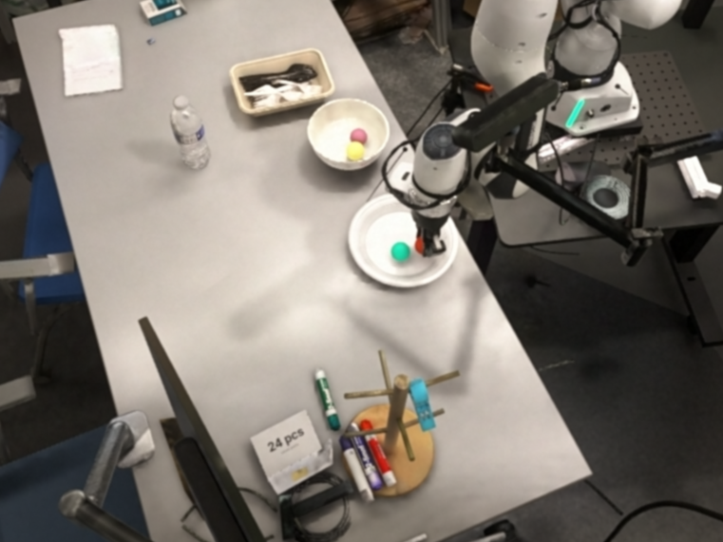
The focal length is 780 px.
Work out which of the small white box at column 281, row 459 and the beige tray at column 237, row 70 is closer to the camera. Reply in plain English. Weighing the small white box at column 281, row 459 against the beige tray at column 237, row 70 for camera distance, the nearer is the small white box.
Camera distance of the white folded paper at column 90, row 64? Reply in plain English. The picture puts the white folded paper at column 90, row 64 at a depth of 1.86 m.
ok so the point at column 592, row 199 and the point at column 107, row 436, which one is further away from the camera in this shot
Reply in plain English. Comparing how far the point at column 592, row 199 and the point at column 107, row 436 are from the camera, the farther is the point at column 592, row 199.
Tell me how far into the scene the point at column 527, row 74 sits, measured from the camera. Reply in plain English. The picture puts the point at column 527, row 74 at a depth of 1.17 m.
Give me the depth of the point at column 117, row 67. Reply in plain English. Along the camera's viewing axis, the point at column 117, row 67 is 1.85 m out.
